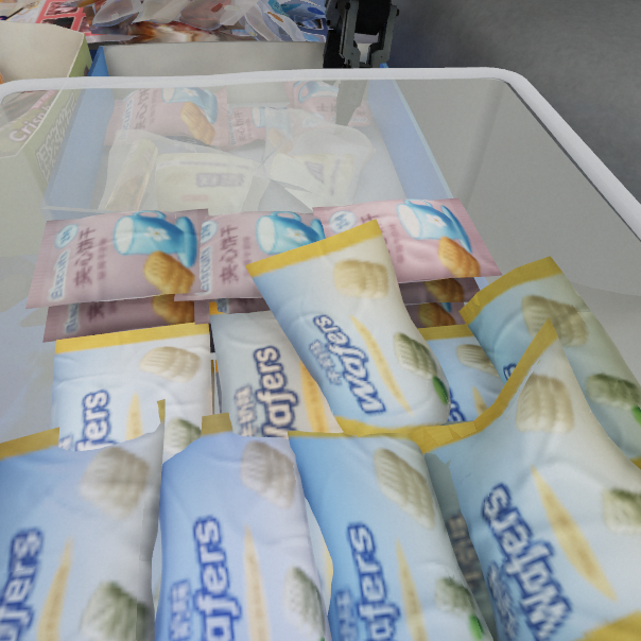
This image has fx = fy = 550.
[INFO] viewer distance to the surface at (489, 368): 30 centimeters.
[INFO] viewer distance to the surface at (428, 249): 30 centimeters.
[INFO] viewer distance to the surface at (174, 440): 25 centimeters.
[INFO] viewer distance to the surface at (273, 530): 22 centimeters.
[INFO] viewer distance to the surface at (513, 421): 23 centimeters.
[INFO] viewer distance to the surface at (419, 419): 26 centimeters.
